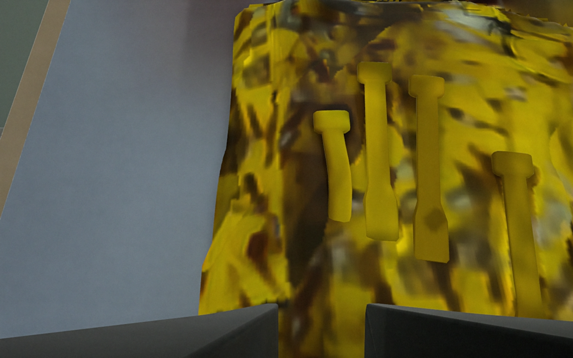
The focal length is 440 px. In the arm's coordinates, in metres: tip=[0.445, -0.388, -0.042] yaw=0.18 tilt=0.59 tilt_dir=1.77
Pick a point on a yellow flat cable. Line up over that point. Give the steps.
Yellow flat cable: at (379, 210)
Spot straight below the gripper: (316, 346)
Error right in the image ≈ 0.018 m
Error up in the image ≈ 0.034 m
Image right, in the arm's axes = (cos(yaw), sin(yaw)) = (cos(0.18), sin(0.18)) = (0.984, 0.179)
Image up, in the arm's axes = (-sin(yaw), cos(yaw)) = (-0.179, 0.984)
Move = error right × image right + error up × image up = 0.018 × (0.984, 0.179) + 0.034 × (-0.179, 0.984) = (0.012, 0.037) m
New position = tip + move = (0.445, -0.388) + (0.012, 0.037) = (0.457, -0.351) m
Distance to move = √(0.012² + 0.037²) = 0.039 m
Lined up before moving (within 0.02 m)? 0.039 ≥ 0.02, so no
